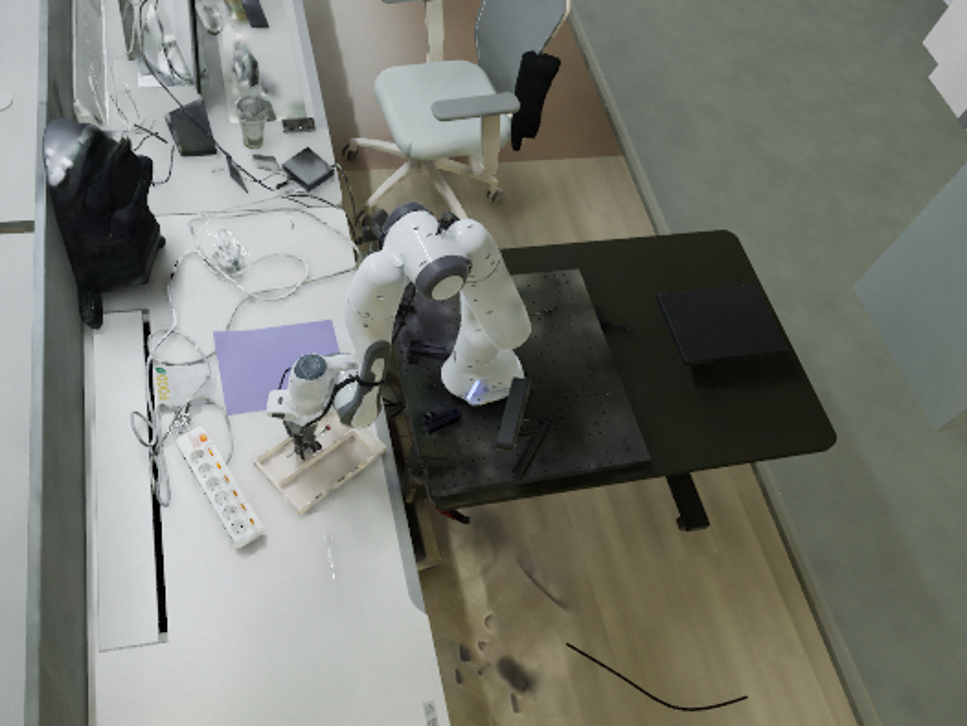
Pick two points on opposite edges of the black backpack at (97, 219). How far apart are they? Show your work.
Real size: about 21.8 cm
Opposite edges: (58, 227), (148, 209)
Size in the image = sqrt((148 - 58)^2 + (227 - 209)^2) = 92 px
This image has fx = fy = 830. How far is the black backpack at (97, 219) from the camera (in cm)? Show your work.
Depth = focal length * real size / size in the image = 830 * 21.8 / 92 = 196.7 cm
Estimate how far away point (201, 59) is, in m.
2.81
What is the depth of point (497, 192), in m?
3.61
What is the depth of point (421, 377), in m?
2.26
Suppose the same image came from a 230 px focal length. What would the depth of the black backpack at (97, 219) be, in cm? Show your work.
Depth = focal length * real size / size in the image = 230 * 21.8 / 92 = 54.5 cm
